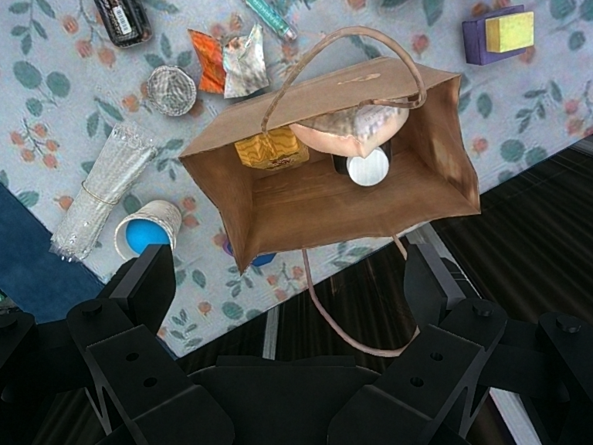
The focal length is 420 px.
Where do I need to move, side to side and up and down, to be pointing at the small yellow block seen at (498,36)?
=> Right by 21.4 centimeters; up by 8.2 centimeters
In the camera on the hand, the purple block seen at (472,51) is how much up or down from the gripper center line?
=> Up by 6.7 centimeters
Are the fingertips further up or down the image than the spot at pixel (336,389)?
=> Up
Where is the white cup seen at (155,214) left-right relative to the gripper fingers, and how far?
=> Left by 17.7 centimeters
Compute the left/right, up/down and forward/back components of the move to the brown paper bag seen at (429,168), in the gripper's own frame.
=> Right by 14.0 centimeters; down by 4.3 centimeters; forward by 27.8 centimeters
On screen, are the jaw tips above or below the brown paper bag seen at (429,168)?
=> Below
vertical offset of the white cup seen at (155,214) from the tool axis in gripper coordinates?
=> Down by 12.4 centimeters
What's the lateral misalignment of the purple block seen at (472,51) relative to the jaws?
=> Right by 21.0 centimeters
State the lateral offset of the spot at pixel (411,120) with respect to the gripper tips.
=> Right by 12.6 centimeters
